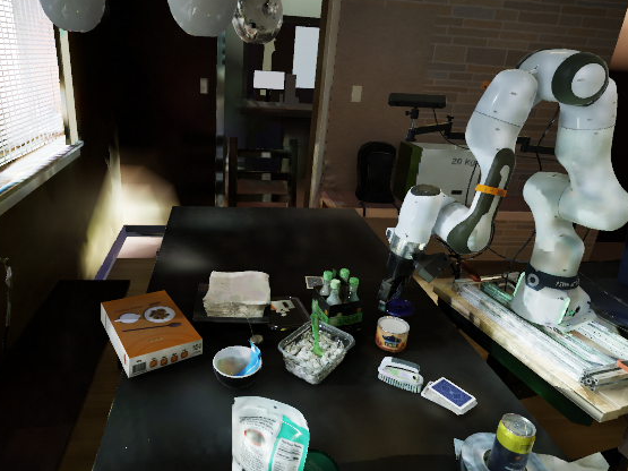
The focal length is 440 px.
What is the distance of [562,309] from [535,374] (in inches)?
7.16

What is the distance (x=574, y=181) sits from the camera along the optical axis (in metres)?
1.11

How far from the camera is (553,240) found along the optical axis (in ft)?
3.92

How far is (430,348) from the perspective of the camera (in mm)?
1274

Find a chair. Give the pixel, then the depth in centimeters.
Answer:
[293, 170], 257.8 centimeters

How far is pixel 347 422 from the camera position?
98.1 centimetres

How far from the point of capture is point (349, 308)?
1247mm

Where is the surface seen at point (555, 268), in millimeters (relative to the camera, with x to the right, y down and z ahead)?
(618, 86, 1205)

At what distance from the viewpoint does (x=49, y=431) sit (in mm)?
1191

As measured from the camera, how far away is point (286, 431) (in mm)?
734

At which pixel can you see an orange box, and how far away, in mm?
(144, 331), 1120 mm

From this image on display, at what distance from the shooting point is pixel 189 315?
1.30 metres

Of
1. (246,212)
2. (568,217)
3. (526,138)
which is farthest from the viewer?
(246,212)

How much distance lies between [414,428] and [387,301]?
31.8 centimetres

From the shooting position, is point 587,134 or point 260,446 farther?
point 587,134

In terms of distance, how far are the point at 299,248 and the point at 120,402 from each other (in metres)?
1.01

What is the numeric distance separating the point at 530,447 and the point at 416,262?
45.3 centimetres

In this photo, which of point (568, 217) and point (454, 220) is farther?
point (568, 217)

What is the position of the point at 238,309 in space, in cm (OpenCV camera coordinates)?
(-21.8, 21.2, 124.7)
